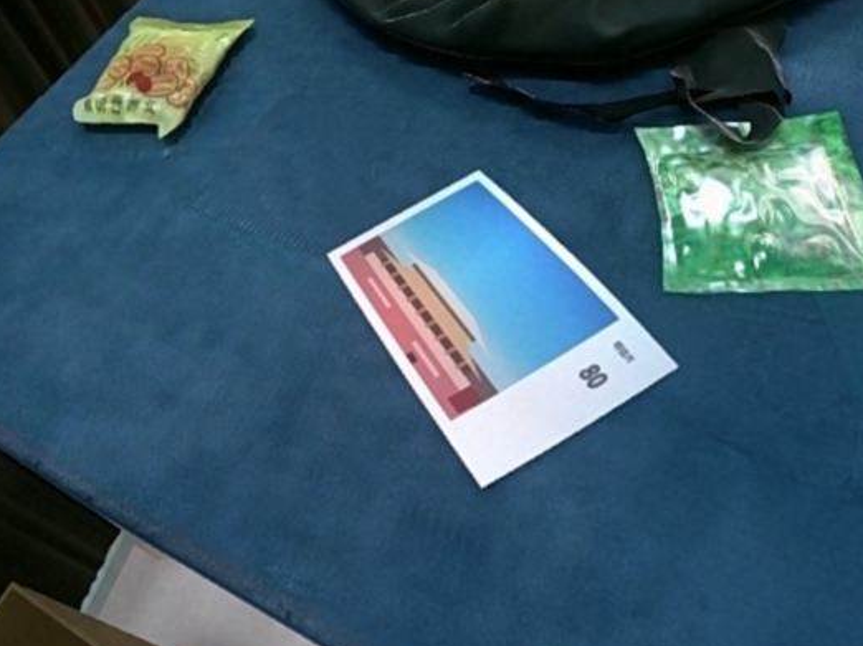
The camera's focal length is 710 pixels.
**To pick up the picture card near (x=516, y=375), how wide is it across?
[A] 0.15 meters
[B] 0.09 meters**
[B] 0.09 meters

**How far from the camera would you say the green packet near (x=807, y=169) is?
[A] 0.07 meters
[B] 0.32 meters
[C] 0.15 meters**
[B] 0.32 meters

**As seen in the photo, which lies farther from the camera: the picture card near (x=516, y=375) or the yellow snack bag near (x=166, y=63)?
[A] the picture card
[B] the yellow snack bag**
[B] the yellow snack bag

